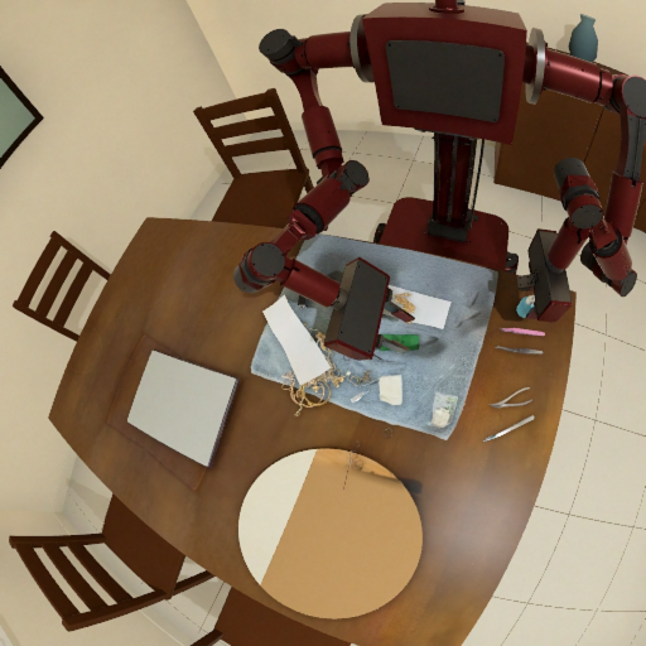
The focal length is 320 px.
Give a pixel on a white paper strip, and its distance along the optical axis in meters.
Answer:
(281, 327), 0.746 meters

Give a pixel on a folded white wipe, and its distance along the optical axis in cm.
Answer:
(389,395), 62.5 cm

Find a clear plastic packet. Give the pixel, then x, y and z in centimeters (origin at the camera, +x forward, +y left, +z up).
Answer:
[444,418], at (57.1, -23.8, -18.6)

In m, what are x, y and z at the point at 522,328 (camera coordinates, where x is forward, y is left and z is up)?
(0.615, -0.448, -0.013)

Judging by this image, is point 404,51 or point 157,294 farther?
point 157,294

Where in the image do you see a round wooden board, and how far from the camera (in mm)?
(347,540), 520 mm

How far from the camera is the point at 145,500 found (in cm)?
66.0

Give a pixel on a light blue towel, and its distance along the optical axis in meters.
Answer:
(457, 343), 0.634 meters

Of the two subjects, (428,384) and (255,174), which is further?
(255,174)

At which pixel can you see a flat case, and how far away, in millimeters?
(165, 405), 737 millimeters

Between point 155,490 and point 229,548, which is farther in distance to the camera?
point 155,490

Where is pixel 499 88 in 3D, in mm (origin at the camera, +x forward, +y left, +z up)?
(422, -335, 446)

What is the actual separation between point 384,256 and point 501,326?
1.082 feet

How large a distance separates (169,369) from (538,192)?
2.141m

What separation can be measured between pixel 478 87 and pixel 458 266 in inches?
16.34

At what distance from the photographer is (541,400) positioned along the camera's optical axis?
0.544m

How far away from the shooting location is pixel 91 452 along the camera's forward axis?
0.759 meters

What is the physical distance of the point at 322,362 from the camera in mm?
689

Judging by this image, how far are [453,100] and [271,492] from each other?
89.4 centimetres

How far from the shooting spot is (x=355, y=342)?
500mm

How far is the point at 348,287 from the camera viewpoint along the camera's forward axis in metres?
0.524

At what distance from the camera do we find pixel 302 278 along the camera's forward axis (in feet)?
1.547

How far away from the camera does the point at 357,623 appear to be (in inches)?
17.49
